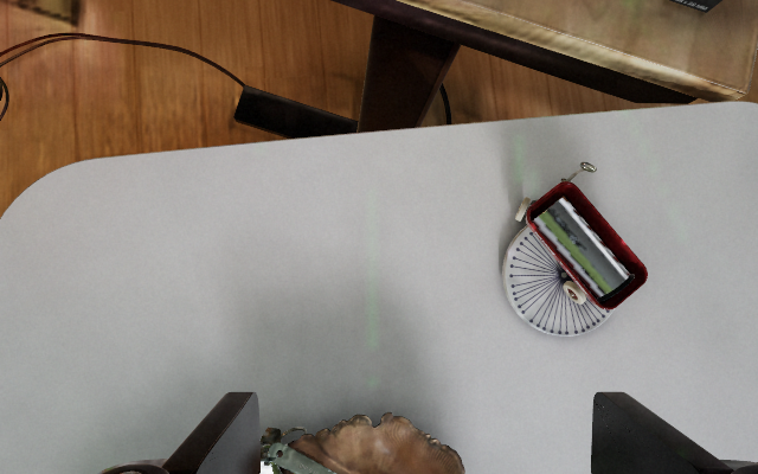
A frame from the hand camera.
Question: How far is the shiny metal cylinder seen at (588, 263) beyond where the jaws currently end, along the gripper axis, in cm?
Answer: Around 26.5cm

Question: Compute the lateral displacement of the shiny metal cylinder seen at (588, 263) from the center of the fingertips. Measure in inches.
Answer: Right: 5.7in

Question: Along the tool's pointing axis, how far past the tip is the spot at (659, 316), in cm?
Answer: Around 32.7cm

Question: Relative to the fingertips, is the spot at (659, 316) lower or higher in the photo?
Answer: Higher

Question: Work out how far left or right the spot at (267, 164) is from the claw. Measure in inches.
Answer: Left: 4.2in

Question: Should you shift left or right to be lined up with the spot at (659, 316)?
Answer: Right

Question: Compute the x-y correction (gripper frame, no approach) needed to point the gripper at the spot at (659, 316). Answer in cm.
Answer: Right: 23.2cm and down: 4.4cm

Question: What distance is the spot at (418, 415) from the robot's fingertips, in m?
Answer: Around 0.320m

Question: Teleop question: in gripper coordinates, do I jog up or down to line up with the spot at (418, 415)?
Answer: Down

